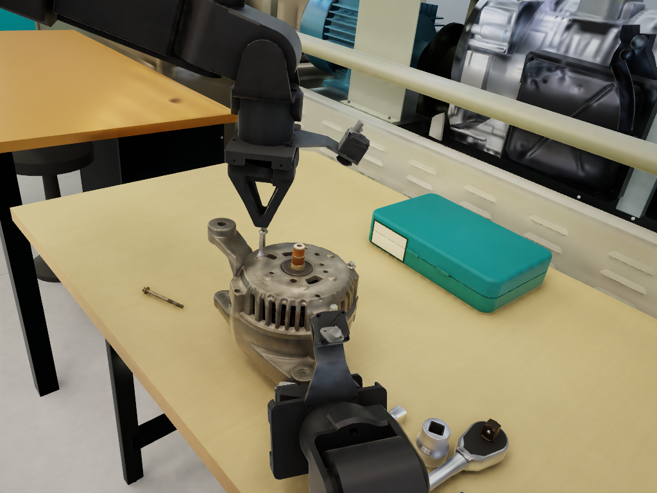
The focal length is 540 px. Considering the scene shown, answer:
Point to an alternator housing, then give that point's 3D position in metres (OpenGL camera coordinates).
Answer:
[260,277], at (-0.069, -0.032, -0.550)

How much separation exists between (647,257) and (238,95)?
26.57 inches

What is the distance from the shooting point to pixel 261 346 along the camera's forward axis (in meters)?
0.55

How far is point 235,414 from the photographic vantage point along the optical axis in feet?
1.82

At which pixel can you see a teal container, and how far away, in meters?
(489, 259), 0.775 meters

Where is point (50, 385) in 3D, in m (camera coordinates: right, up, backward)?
(-0.767, -0.383, -1.485)

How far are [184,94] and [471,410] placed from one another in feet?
4.21

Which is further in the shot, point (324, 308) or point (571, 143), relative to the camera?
point (571, 143)

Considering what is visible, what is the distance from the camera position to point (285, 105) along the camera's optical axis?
51.6 centimetres

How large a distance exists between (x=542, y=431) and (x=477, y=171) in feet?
1.82

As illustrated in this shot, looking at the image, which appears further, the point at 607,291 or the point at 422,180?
the point at 422,180

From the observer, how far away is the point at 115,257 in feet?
2.57

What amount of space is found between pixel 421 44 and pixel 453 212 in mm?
611

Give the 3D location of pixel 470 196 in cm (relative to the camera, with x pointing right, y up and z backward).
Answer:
(27.5, 9.6, -104.1)

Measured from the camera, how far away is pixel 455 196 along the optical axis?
1068 mm

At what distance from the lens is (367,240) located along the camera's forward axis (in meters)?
0.91

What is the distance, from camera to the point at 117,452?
1354mm

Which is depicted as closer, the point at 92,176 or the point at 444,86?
the point at 444,86

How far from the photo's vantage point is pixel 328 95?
4.469 feet
